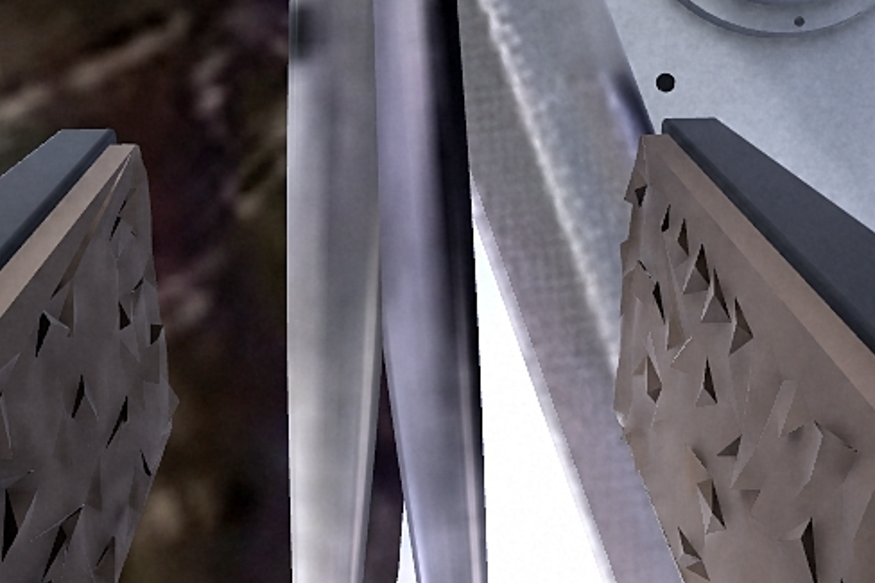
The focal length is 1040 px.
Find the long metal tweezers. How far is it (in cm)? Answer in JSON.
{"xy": [395, 252], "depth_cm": 8.8}
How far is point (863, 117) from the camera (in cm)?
67.0
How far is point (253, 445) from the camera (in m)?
0.18
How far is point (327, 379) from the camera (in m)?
0.09
